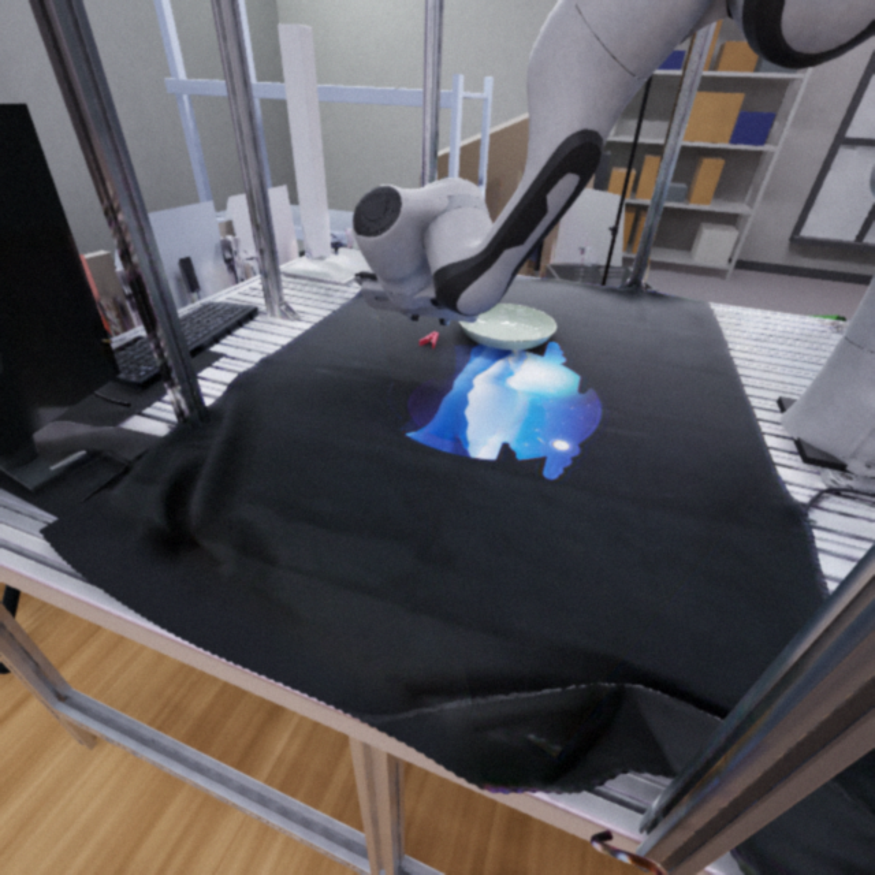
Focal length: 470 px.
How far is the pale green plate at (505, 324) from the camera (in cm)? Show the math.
Real span ≈ 19.4 cm
Opposite edges: (461, 326), (556, 326)
Span in pixels = 556 − 461 = 95 px
Depth = focal length × real span / span in pixels = 470 × 19.4 / 95 = 96.0 cm
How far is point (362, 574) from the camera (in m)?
0.47
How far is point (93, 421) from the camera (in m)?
0.67
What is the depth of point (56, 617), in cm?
123.4
